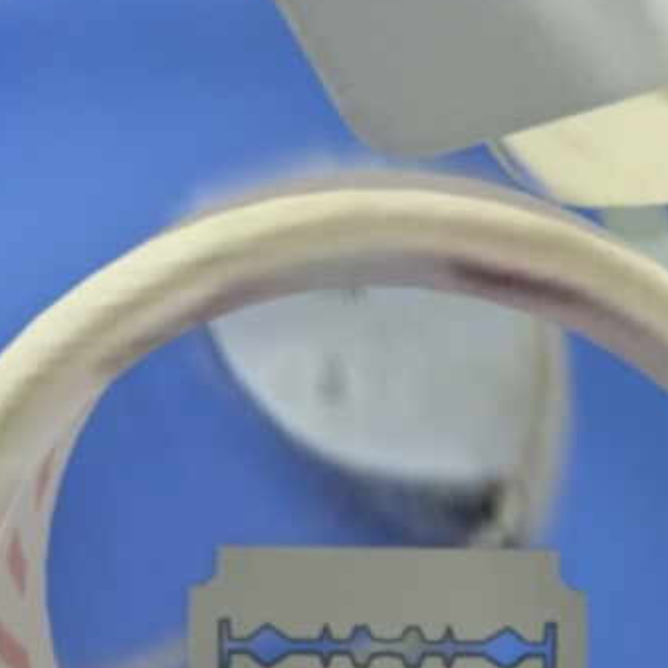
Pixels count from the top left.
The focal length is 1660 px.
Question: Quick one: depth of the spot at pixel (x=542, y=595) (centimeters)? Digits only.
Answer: 17.4

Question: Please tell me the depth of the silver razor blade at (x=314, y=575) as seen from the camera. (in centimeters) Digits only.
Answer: 17.4

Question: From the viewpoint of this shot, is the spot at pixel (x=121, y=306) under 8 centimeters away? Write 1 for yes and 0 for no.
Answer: 0

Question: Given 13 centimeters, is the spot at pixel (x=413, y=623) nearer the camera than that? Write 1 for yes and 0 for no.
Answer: 0

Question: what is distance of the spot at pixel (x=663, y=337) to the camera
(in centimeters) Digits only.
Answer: 13.7

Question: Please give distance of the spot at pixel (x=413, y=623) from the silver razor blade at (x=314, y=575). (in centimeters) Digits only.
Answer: 1.1

